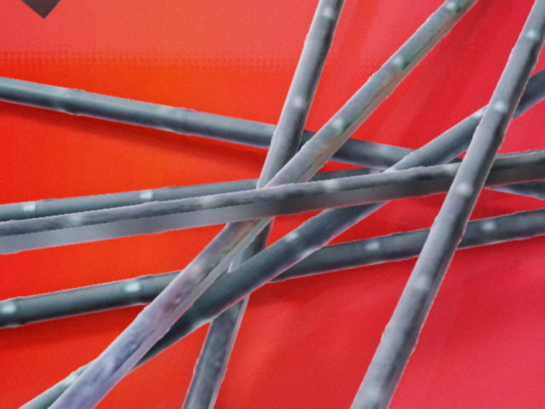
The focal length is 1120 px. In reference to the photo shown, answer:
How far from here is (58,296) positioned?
0.444 m

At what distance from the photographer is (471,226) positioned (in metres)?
0.459

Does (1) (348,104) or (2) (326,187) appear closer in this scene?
(2) (326,187)

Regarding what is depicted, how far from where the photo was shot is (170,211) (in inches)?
16.11

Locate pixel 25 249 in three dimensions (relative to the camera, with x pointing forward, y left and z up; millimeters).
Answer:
(400, 89, -16)

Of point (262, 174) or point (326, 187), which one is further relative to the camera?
point (262, 174)

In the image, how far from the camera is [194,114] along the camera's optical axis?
487 millimetres

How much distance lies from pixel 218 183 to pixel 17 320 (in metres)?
0.101

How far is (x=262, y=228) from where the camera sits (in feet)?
1.417

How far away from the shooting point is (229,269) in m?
0.436

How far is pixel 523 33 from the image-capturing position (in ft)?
1.562

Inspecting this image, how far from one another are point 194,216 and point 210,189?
0.063m

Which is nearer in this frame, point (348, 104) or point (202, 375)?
point (202, 375)

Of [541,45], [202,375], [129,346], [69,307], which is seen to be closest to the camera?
[129,346]

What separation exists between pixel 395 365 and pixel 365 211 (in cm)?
9.2

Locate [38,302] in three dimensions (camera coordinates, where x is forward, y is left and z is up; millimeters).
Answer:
(442, 93, -39)

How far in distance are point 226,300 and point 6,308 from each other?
92 millimetres

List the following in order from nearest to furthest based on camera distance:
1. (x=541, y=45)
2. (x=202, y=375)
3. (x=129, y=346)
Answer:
1. (x=129, y=346)
2. (x=202, y=375)
3. (x=541, y=45)

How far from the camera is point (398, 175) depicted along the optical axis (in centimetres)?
43.0

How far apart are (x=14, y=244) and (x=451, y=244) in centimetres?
15.5

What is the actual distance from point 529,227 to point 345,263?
7.8 cm

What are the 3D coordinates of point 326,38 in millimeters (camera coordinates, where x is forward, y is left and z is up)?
(486, -24, 72)

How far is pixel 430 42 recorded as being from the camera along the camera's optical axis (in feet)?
1.651
